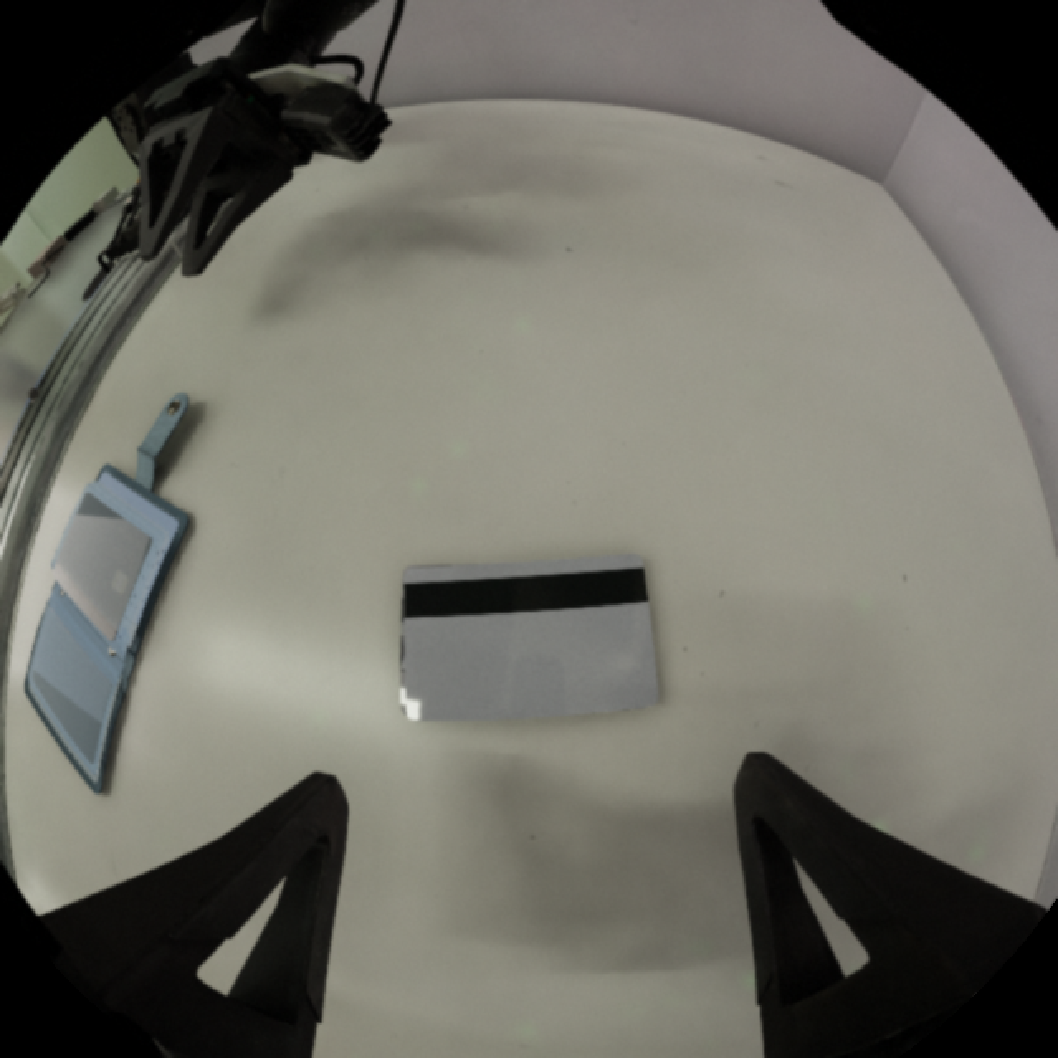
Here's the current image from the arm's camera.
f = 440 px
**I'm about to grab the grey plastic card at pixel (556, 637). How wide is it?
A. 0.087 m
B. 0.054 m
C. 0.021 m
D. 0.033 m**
B.

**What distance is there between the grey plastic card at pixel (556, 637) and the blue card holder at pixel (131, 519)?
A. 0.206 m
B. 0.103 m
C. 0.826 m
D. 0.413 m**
A.

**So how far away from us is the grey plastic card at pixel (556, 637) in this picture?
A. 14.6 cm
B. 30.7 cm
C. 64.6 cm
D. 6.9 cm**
A.

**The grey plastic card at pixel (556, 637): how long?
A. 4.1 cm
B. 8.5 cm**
B.

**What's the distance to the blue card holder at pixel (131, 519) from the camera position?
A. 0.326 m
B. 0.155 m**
B.

